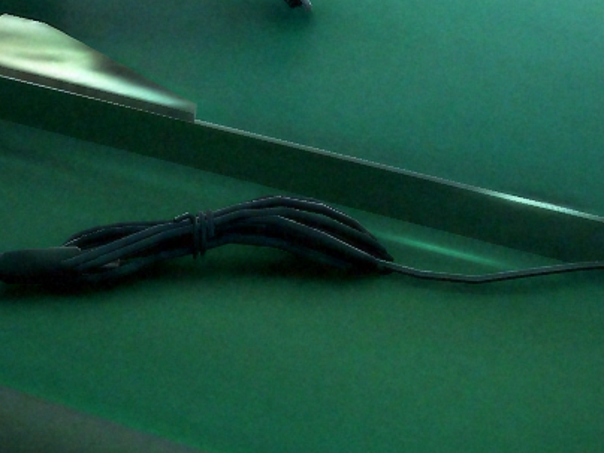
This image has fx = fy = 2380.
The distance from the camera to point column 380, row 311 is 61.4 cm.
The camera sees point column 35, row 452 at a depth of 54.6 cm.
Given point column 99, row 168 and point column 468, row 340, the farther one from the lens is point column 99, row 168.
